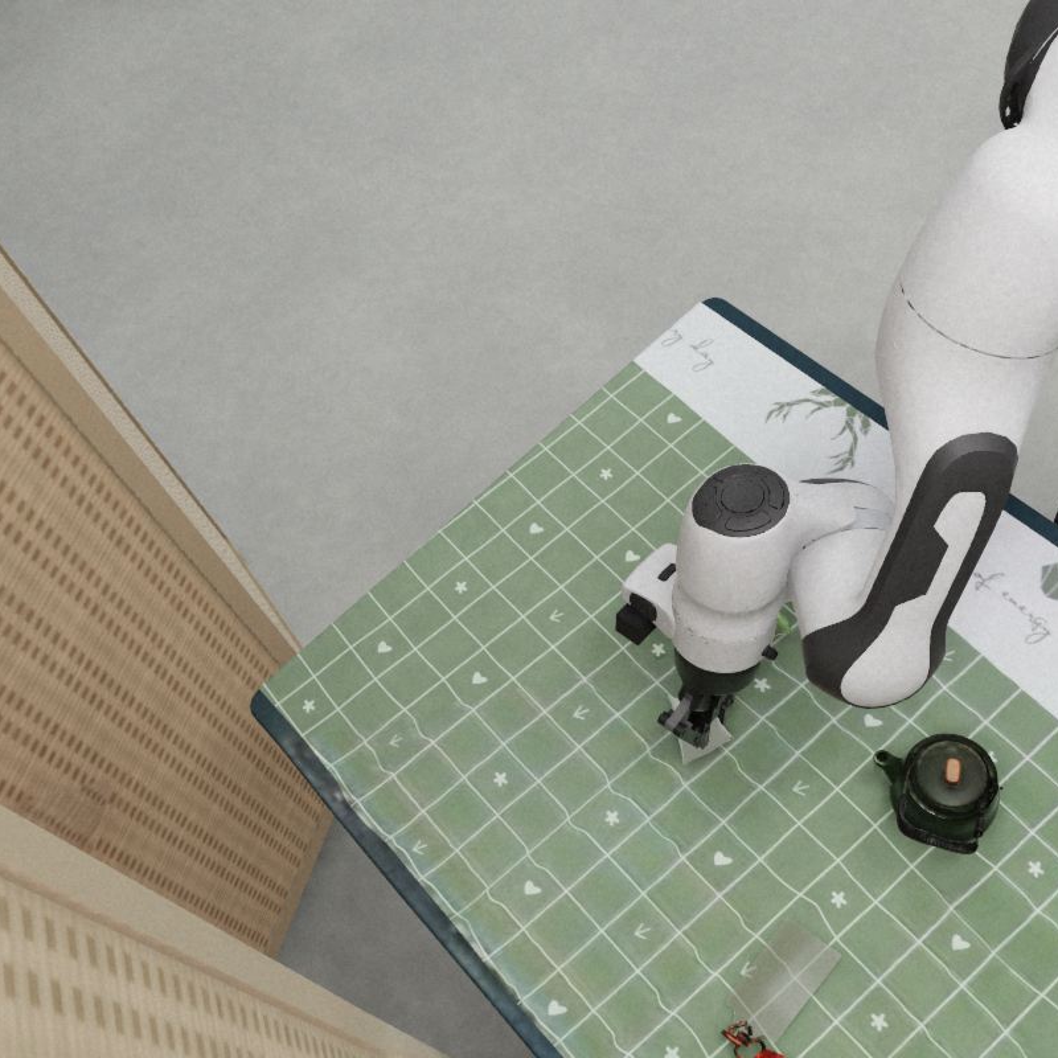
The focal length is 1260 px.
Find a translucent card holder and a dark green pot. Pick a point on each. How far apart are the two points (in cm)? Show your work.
Translucent card holder: pixel (787, 977), depth ~ 108.5 cm
Dark green pot: pixel (910, 813), depth ~ 110.3 cm
Gap in the image plane ~ 17.7 cm
Depth gap = 110.3 - 108.5 = 1.8 cm
Straight-line distance = sqrt(gap in the image plane**2 + depth gap**2) = sqrt(17.7**2 + 1.8**2) = 17.8 cm
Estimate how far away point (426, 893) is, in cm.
117.9
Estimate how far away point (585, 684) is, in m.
1.25
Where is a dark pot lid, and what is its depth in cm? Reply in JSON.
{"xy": [959, 771], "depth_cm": 108.0}
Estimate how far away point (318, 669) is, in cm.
131.3
